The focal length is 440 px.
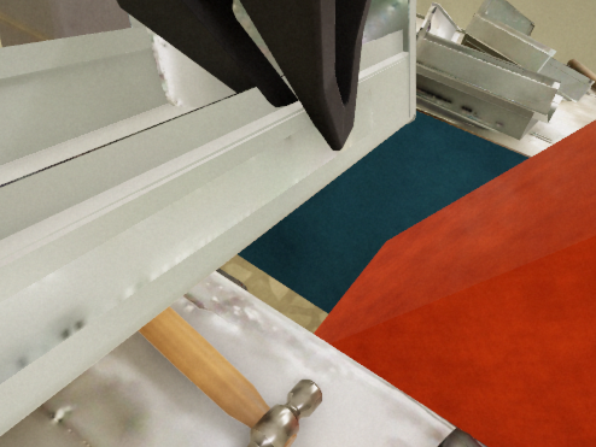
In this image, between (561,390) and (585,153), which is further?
(585,153)

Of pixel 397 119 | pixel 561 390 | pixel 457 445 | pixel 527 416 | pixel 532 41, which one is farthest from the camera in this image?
pixel 532 41

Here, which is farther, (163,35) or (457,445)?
(457,445)

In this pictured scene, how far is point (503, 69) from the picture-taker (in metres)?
0.733

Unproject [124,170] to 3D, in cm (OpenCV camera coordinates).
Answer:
(-3.2, -1.0, 8.3)

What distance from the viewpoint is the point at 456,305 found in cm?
34.1

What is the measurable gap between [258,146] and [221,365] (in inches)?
9.64

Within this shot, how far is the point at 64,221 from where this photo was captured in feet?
0.230

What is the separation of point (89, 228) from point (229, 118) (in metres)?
0.049

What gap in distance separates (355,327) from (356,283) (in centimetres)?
15.1

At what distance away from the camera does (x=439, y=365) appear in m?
0.384

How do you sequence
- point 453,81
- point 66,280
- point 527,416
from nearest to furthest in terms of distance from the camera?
point 66,280
point 527,416
point 453,81

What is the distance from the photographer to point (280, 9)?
90 millimetres

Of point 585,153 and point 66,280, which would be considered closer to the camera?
point 66,280

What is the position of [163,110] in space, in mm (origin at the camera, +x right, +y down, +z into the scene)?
(-94, -80, 313)

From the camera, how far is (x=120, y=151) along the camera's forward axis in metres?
0.082

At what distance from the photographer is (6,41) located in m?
0.603

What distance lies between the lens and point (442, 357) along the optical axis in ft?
1.237

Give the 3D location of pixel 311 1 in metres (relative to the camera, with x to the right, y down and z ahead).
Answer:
(0.003, -0.044, 0.086)

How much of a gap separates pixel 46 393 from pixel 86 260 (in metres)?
0.019

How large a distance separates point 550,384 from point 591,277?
10.5cm

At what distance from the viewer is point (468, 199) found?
0.543 m
